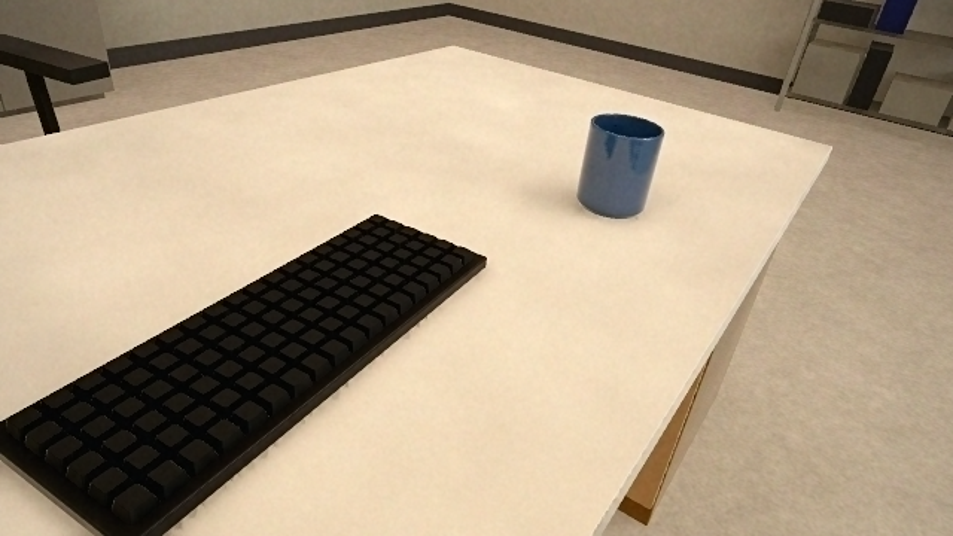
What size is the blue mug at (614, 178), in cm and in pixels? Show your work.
True size ≈ 12.2 cm
Edge pixels: (605, 217), (630, 114)
Size in pixels = √((630 - 605)² + (217 - 114)²) = 106 px
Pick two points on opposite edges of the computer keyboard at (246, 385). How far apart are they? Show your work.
True size ≈ 35.5 cm
Edge pixels: (47, 497), (482, 255)
Size in pixels = √((482 - 47)² + (497 - 255)²) = 498 px
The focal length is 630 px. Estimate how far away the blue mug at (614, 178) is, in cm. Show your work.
Distance = focal length · true size / size in pixels = 630 · 12.2 / 106 = 72.5 cm
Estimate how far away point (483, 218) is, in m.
0.67
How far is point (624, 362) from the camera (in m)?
0.49
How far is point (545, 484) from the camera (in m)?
0.38
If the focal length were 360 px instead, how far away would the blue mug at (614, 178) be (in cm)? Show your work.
Distance = focal length · true size / size in pixels = 360 · 12.2 / 106 = 41.4 cm
